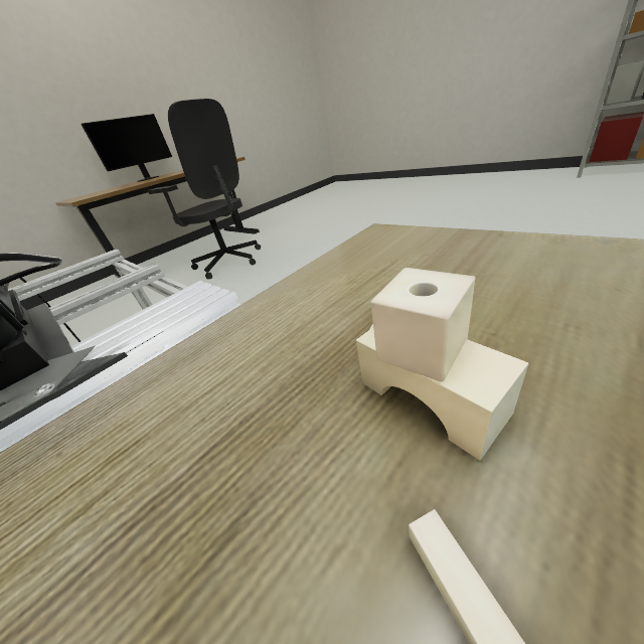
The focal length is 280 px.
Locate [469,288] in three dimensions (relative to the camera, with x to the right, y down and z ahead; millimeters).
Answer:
(53, -12, 101)

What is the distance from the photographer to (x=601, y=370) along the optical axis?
13.2cm

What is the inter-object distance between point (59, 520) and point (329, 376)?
13.6 centimetres

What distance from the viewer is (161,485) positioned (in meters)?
0.127

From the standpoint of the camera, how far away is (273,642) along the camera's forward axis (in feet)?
0.265

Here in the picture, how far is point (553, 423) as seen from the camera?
116 mm

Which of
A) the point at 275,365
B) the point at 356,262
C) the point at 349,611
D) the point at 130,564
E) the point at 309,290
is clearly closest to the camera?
the point at 349,611

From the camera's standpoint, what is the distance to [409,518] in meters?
0.099

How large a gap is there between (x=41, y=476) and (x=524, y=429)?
230 mm

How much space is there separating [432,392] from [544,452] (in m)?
0.047

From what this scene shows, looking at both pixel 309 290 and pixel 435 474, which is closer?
pixel 435 474

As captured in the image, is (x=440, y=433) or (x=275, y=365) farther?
(x=275, y=365)

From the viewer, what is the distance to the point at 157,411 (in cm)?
16.5

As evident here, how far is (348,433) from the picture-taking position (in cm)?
13.0

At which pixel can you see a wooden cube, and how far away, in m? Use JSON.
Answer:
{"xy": [414, 337], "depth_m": 0.101}

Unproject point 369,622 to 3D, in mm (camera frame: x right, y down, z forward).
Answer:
(14, 86, 80)

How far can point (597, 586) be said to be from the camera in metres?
0.078

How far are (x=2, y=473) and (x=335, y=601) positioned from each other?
18.5 centimetres
